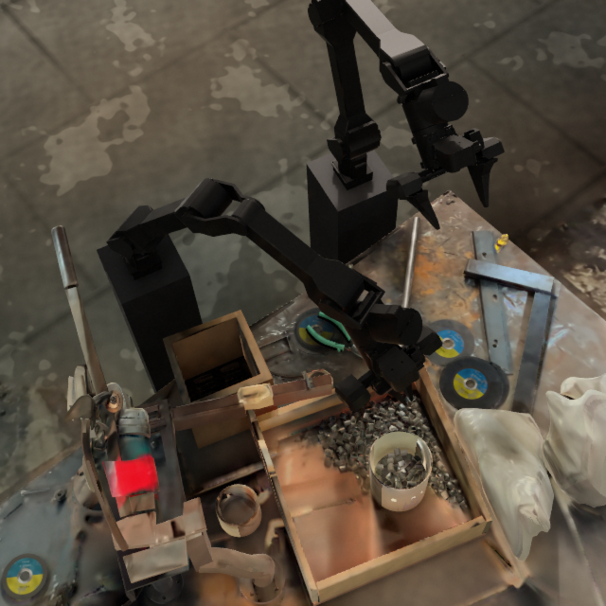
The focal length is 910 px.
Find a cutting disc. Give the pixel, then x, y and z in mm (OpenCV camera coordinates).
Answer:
(306, 316), at (6, 25, 1677)

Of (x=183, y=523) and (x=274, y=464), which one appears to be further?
(x=274, y=464)

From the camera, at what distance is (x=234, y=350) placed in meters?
1.61

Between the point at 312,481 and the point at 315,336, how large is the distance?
0.27 metres

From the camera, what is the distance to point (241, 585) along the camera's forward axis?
55.96 inches

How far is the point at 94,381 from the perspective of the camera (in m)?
1.27

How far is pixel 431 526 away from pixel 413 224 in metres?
0.59

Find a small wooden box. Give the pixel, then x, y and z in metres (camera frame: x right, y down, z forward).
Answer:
(184, 352), at (-0.202, 0.085, 1.546)

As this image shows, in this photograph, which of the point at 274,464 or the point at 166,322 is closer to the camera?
the point at 274,464

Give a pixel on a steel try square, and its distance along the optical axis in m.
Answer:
(543, 301), 1.668 m

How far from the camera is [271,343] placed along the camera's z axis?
5.386 ft

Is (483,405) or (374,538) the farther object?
(483,405)

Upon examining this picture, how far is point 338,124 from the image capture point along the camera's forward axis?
1.71 metres

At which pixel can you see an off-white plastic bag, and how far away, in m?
(511,475), 1.392 m

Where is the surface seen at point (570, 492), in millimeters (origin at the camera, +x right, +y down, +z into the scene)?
(432, 307, 1467)

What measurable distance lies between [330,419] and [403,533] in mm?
226

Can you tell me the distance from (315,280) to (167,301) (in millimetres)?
496

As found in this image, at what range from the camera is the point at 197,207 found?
4.565ft

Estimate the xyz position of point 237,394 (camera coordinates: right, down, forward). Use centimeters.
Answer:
(-10.2, 14.2, 141.0)

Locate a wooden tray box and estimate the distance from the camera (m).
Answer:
[299,469], 1.516 m

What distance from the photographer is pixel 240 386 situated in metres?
1.47

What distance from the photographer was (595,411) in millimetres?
1415
